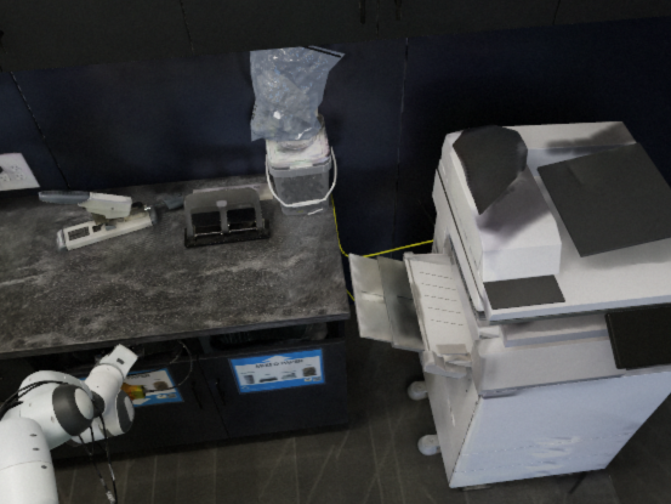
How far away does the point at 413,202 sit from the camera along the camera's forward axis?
2280 millimetres

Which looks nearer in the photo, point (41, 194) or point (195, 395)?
point (41, 194)

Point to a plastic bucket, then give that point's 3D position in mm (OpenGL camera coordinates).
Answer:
[295,183], at (-123, 209, -1812)

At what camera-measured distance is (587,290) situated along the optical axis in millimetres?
1462

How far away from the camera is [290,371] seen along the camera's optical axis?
192.3cm

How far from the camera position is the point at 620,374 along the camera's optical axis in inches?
61.56

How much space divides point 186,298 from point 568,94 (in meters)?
1.415

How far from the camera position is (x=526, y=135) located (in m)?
1.692

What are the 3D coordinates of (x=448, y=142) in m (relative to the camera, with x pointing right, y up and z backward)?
(0.328, 0.317, -1.699)

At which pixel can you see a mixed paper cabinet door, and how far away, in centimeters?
[300, 372], 193.7 centimeters

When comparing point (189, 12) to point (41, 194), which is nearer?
point (189, 12)

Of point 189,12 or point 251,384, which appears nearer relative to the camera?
point 189,12

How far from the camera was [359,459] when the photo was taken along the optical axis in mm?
2280

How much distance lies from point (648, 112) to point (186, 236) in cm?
166.1

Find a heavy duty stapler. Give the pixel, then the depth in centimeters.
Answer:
(103,213), 184.8 centimeters

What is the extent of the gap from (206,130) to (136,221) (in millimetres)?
372

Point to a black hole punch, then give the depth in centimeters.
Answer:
(217, 204), 183.2 centimeters

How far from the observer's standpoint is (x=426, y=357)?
5.190ft

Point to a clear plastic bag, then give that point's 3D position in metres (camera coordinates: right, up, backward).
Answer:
(284, 83), at (-0.144, 0.477, -1.663)

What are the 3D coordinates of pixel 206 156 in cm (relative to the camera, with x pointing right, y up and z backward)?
(-43.4, 32.4, -199.4)

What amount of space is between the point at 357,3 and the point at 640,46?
1.080 metres

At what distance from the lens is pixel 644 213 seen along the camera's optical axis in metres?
1.470
